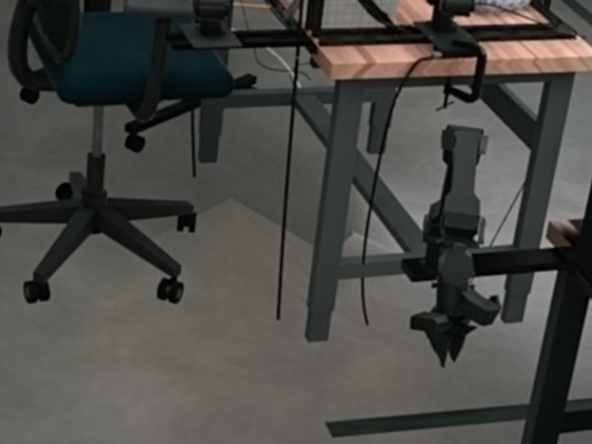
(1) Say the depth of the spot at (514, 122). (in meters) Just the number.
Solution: 4.73
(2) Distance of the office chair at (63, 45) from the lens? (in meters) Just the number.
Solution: 4.34
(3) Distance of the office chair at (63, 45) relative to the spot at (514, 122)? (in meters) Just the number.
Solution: 1.31
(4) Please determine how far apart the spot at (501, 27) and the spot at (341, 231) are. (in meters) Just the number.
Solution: 0.70
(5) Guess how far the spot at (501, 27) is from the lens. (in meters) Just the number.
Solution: 4.42
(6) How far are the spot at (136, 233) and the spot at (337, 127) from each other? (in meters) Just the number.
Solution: 0.79
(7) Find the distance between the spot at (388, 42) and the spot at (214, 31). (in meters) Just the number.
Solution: 0.47
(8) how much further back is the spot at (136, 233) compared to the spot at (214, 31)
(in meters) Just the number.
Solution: 0.64
